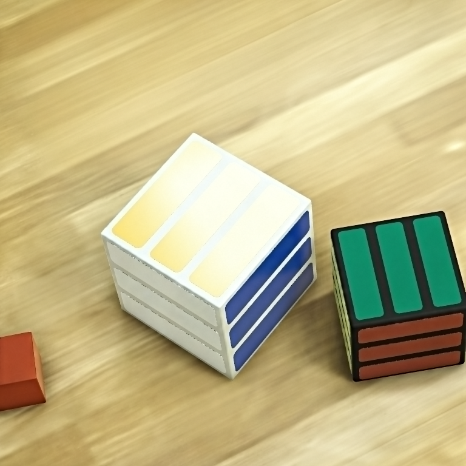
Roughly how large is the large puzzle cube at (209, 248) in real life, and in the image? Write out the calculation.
True span ≈ 9.5 cm
Opposite edges: (139, 190), (287, 313)
Span in pixels = sqrt((287 - 139)^2 + (313 - 190)^2) = 192 px
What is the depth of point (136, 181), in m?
0.812
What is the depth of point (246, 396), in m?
0.740
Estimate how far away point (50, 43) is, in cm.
86.8
